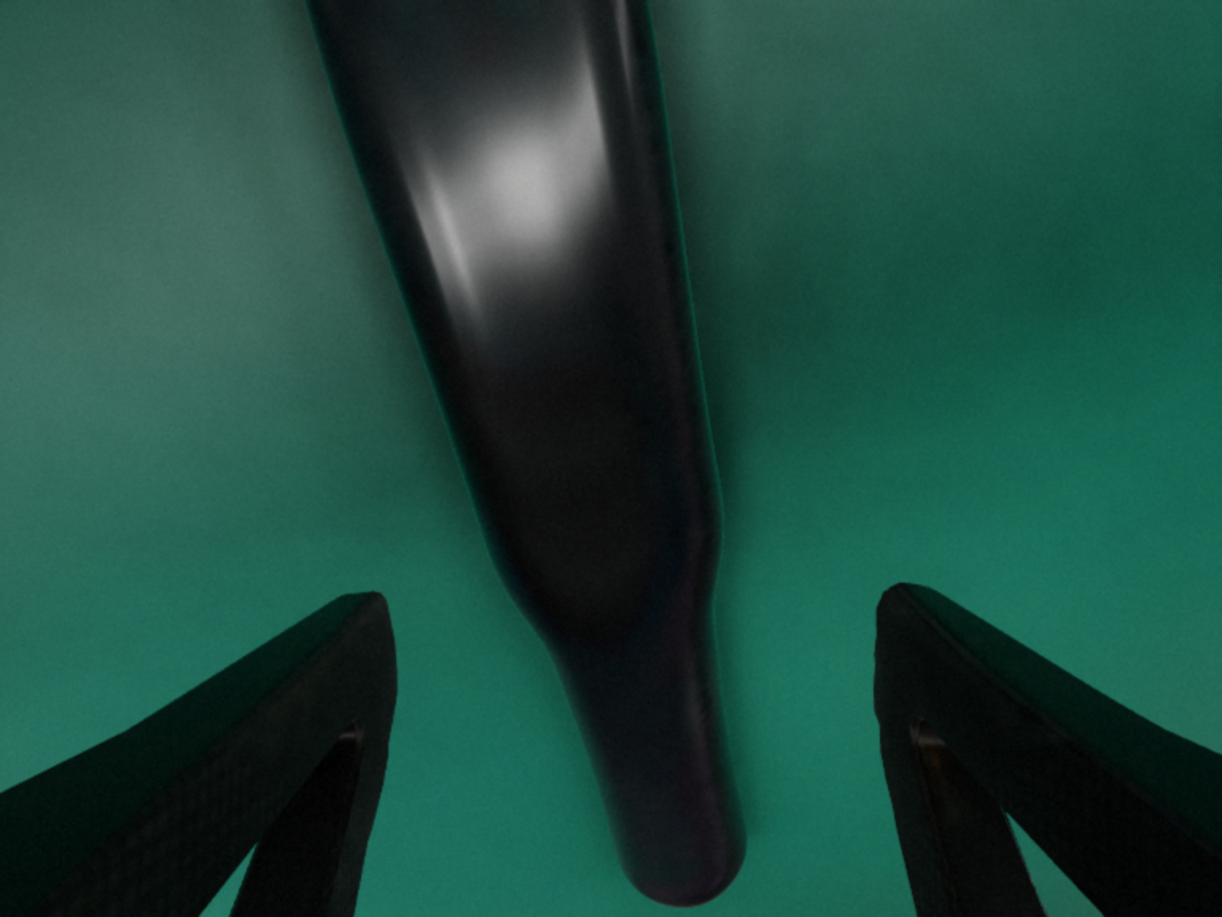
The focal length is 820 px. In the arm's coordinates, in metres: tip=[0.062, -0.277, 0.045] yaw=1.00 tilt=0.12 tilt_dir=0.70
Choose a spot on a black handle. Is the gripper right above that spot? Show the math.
Black handle: at (537, 174)
Spot straight below the gripper: (602, 466)
Offset right in the image ≈ -0.008 m
Offset up in the image ≈ 0.042 m
Image right, in the arm's axes = (cos(yaw), sin(yaw)) = (cos(1.00), sin(1.00)) = (0.540, 0.841)
Image up, in the arm's axes = (-sin(yaw), cos(yaw)) = (-0.841, 0.540)
Move = offset right * image right + offset up * image up = -0.008 * (0.540, 0.841) + 0.042 * (-0.841, 0.540) = (-0.040, 0.016) m
Goal = tip + move = (0.062, -0.277) + (-0.040, 0.016) = (0.022, -0.261) m
Length of the move = sqrt((-0.040)^2 + 0.016^2) = 0.043 m
Lined up (within 0.02 m)? 0.043 >= 0.02, so no
